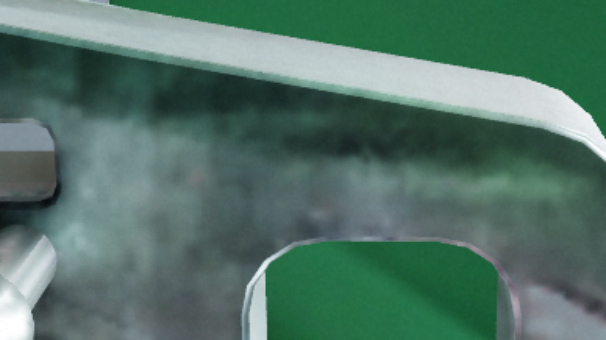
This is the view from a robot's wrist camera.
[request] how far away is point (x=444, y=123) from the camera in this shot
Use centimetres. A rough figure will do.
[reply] 13 cm or so.
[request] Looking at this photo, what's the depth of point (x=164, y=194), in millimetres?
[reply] 135 mm from the camera.
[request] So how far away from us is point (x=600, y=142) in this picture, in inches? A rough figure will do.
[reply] Looks like 5 in.
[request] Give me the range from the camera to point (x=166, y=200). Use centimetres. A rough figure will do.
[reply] Point (x=166, y=200) sits about 14 cm away.
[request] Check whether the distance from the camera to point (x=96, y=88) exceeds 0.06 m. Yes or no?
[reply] Yes.
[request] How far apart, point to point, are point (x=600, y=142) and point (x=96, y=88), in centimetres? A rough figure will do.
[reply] Estimated: 6 cm.
